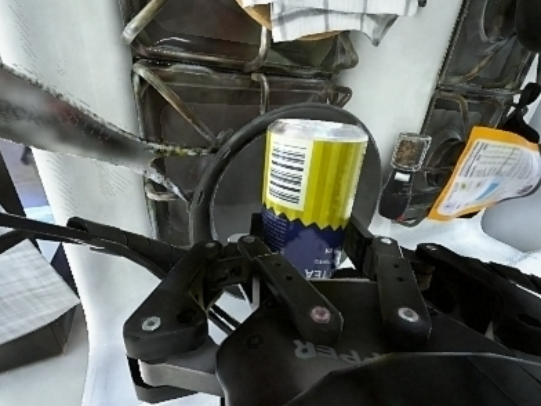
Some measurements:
Sideways distance, fingertips to the food pouch at pixel (503, 166)? Round it. Write numbers in words.

thirteen inches right

Which direction, up or down in its own view, must the hand go to point right at the grinder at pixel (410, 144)?

up

hmm, the grate at pixel (450, 95)... left of my hand or right?

right

